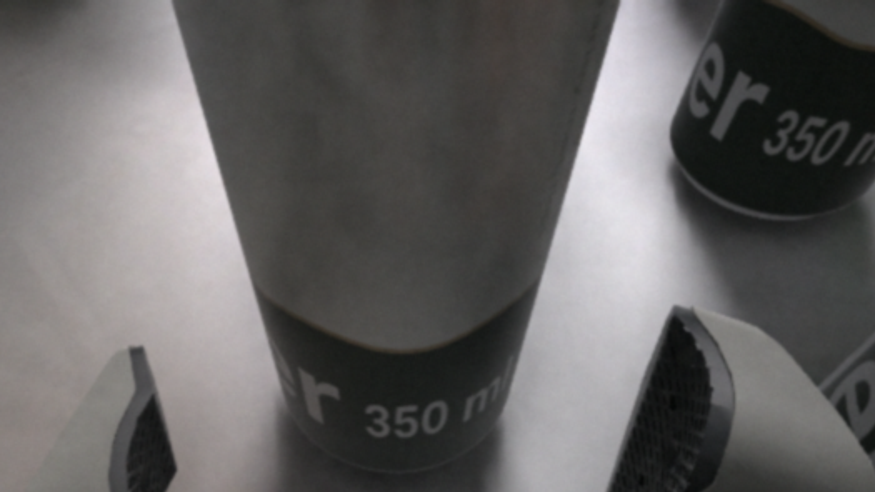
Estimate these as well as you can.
In which direction and by how much should the end effector translate sideways to align with the spot at (865, 60)? Tell me briefly. Answer: From here, 103 mm to the right.
Could you estimate how far the spot at (660, 217) is from the fingertips of the gripper? Tell me briefly. Answer: 115 mm from the fingertips.
If the end effector travels 30 mm straight along where it's pointed, does it stop short of the spot at (865, 60)? Return a boolean. Answer: True
